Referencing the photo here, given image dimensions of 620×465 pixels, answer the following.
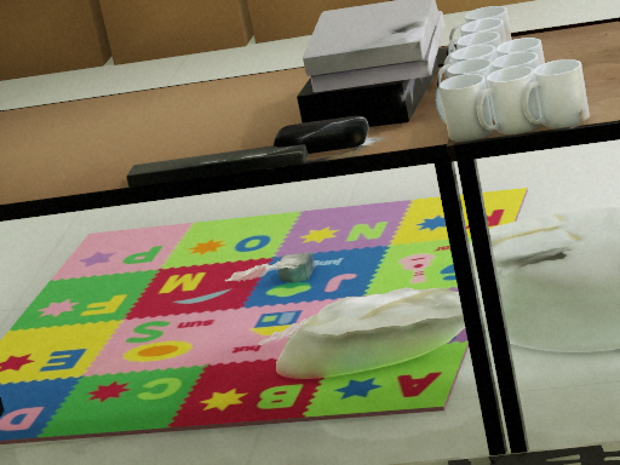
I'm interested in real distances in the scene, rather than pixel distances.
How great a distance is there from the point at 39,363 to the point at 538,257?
124.6 cm

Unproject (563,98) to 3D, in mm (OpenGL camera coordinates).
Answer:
(436, 230, -3790)

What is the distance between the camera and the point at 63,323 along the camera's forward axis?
17.485 ft

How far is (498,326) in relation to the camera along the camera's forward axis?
3.957 m

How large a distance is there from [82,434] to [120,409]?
4.61 inches

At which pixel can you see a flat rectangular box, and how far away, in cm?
[362, 49], 396.9 cm

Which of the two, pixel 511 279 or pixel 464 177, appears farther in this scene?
pixel 511 279

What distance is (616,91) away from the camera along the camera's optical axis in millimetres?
3940

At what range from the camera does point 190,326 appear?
202.88 inches

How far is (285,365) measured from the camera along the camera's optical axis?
475.1cm

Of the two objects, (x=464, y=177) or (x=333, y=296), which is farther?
(x=333, y=296)

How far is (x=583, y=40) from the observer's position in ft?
14.016

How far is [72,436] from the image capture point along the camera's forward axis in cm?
471.4

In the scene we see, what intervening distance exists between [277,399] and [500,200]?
1.099 metres

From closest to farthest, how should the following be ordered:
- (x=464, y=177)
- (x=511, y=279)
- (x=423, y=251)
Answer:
(x=464, y=177), (x=511, y=279), (x=423, y=251)

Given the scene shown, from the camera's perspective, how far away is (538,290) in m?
4.564

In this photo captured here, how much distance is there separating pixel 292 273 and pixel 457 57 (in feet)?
4.422

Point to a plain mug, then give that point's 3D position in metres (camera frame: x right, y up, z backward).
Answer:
(460, 91), at (0.260, 0.244, -3.811)

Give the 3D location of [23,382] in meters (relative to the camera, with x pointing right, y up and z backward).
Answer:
(-0.654, -0.342, -5.039)
